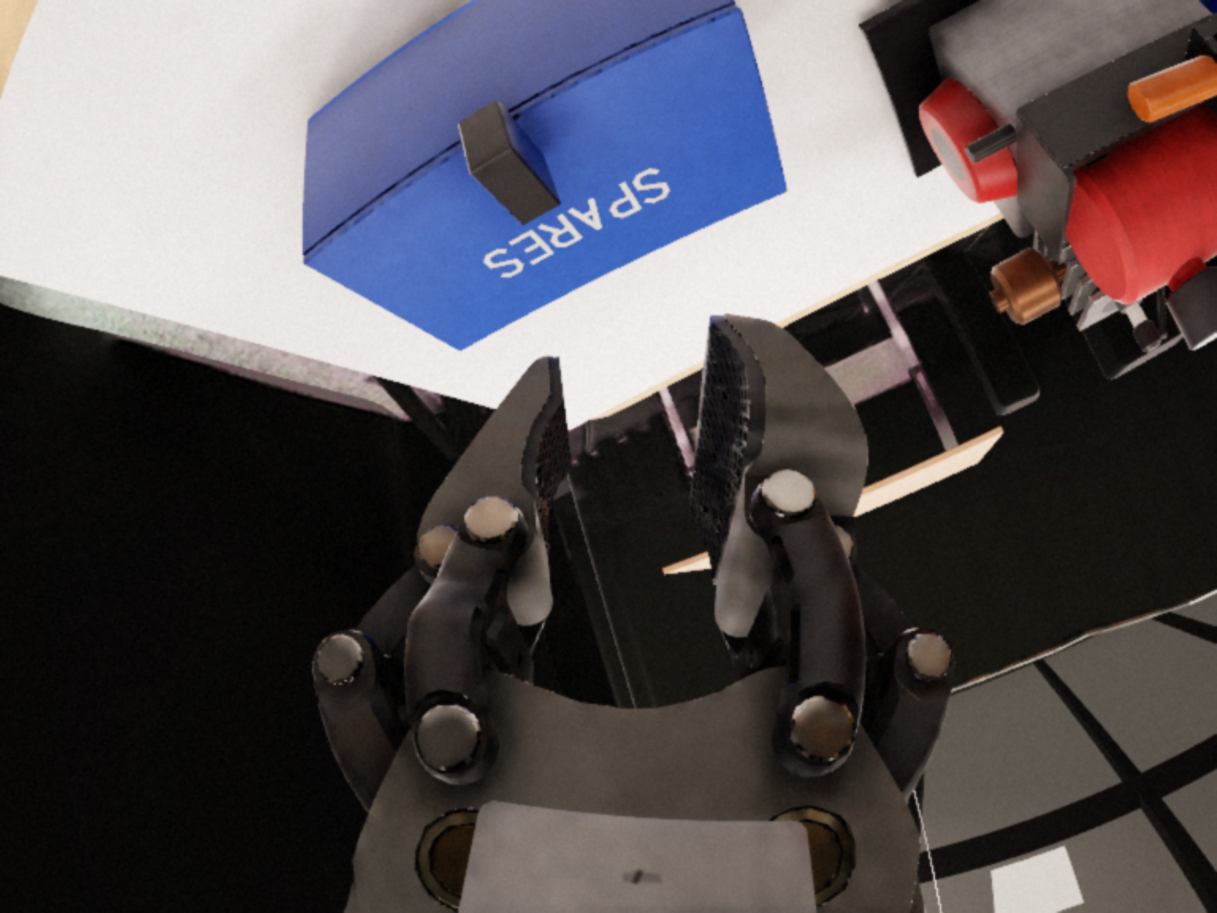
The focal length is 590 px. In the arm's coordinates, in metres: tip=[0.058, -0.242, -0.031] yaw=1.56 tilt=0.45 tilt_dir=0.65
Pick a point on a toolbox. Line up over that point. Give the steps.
Toolbox: pixel (574, 152)
Where the gripper would land: (558, 165)
Gap right in the image ~ 0.005 m
Gap up in the image ~ 0.004 m
Image right, in the arm's axes = (cos(yaw), sin(yaw)) = (cos(1.56), sin(1.56)) = (0.011, 1.000)
Image up, in the arm's axes = (-sin(yaw), cos(yaw)) = (-1.000, 0.011)
Move = gap right * image right + gap up * image up = 0.005 * (0.011, 1.000) + 0.004 * (-1.000, 0.011) = (-0.004, 0.005) m
Goal = tip + move = (0.058, -0.242) + (-0.004, 0.005) = (0.054, -0.237) m
Length of the move = sqrt((-0.004)**2 + 0.005**2) = 0.006 m
Lined up before moving (within 0.02 m)? 0.006 < 0.02, so yes
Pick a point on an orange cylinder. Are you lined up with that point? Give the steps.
Orange cylinder: pixel (1144, 99)
Where the gripper would land: (558, 165)
Gap right in the image ~ 0.193 m
Gap up in the image ~ 0.043 m
Image right, in the arm's axes = (cos(yaw), sin(yaw)) = (cos(1.56), sin(1.56)) = (0.011, 1.000)
Image up, in the arm's axes = (-sin(yaw), cos(yaw)) = (-1.000, 0.011)
Move = gap right * image right + gap up * image up = 0.193 * (0.011, 1.000) + 0.043 * (-1.000, 0.011) = (-0.041, 0.193) m
Goal = tip + move = (0.058, -0.242) + (-0.041, 0.193) = (0.017, -0.049) m
Length of the move = sqrt((-0.041)**2 + 0.193**2) = 0.197 m
Lined up (within 0.02 m)? 0.197 >= 0.02, so no
